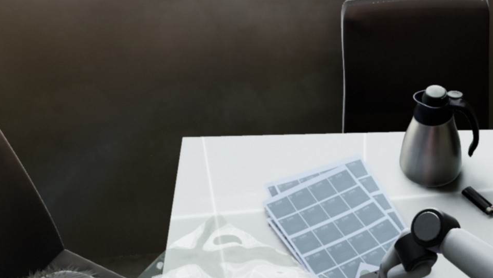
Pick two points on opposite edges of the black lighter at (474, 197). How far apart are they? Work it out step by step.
Physical size: about 8.0 cm
Opposite edges: (464, 188), (492, 212)
Apparent size = sqrt((492 - 464)^2 + (212 - 188)^2) = 37 px
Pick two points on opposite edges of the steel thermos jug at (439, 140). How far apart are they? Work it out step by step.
Physical size: about 15.1 cm
Opposite edges: (405, 133), (474, 149)
Apparent size = sqrt((474 - 405)^2 + (149 - 133)^2) = 71 px
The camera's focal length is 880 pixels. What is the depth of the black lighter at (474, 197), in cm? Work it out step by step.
Distance = focal length * physical size / apparent size = 880 * 8.0 / 37 = 190.3 cm
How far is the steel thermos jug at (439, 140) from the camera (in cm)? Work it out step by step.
Distance = focal length * physical size / apparent size = 880 * 15.1 / 71 = 187.2 cm
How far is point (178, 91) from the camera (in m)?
2.320
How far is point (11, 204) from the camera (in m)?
1.998
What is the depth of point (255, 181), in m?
1.895
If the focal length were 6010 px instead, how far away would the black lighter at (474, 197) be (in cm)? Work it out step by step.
Distance = focal length * physical size / apparent size = 6010 * 8.0 / 37 = 1299.5 cm
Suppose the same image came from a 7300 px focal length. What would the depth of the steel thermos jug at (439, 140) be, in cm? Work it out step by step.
Distance = focal length * physical size / apparent size = 7300 * 15.1 / 71 = 1552.5 cm
